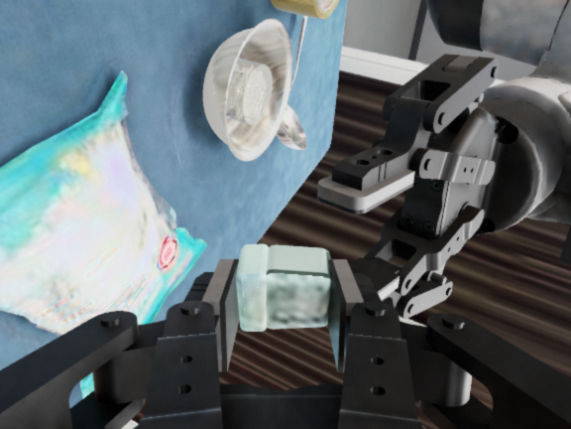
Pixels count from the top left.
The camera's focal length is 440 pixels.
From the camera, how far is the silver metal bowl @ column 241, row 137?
46.0 centimeters
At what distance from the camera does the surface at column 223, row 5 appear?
39.2 centimeters
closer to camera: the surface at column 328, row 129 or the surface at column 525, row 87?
The surface at column 525, row 87
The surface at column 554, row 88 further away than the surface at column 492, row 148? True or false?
True
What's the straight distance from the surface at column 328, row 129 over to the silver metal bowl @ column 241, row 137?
37.8 centimeters
